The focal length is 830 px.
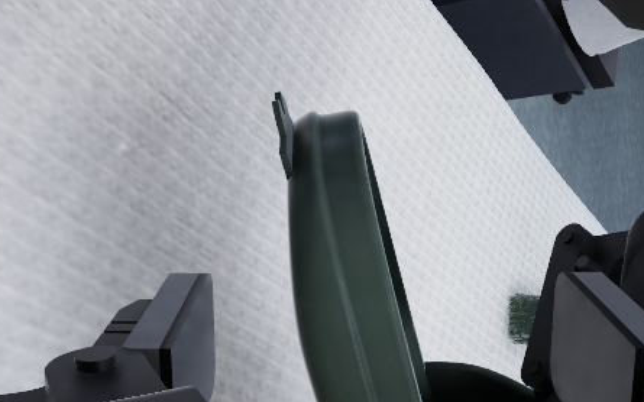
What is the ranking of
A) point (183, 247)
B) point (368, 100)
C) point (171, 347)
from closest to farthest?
point (171, 347) → point (183, 247) → point (368, 100)

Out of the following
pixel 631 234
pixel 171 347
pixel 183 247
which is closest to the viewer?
pixel 171 347

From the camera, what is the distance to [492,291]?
55.6 centimetres

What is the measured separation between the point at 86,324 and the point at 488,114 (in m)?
0.349

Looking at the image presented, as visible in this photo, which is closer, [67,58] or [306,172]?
[306,172]

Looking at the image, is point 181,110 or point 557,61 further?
point 557,61

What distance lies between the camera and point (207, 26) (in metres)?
0.352

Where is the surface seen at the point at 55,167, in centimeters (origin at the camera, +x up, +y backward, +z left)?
(1.2, -28.7, 9.1)

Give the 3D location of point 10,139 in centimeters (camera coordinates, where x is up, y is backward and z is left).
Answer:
(2.0, -27.4, 10.2)

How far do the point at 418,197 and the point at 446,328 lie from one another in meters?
0.083

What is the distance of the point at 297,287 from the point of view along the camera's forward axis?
8.89 inches

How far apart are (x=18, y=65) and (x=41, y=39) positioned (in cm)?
1.4

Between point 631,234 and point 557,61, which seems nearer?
point 631,234

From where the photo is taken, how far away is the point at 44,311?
0.280 meters

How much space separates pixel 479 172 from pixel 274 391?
241 millimetres

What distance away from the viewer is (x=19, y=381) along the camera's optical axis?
0.271 metres

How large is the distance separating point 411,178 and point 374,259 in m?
0.261

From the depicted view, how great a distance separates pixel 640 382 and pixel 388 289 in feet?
0.385

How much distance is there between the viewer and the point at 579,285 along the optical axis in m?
0.134

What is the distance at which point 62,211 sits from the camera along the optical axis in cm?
28.8

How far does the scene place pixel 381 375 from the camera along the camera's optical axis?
0.750 ft

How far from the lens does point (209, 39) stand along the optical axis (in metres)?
0.353

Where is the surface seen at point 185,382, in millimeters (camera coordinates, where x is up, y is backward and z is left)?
(-26, -120, 20)
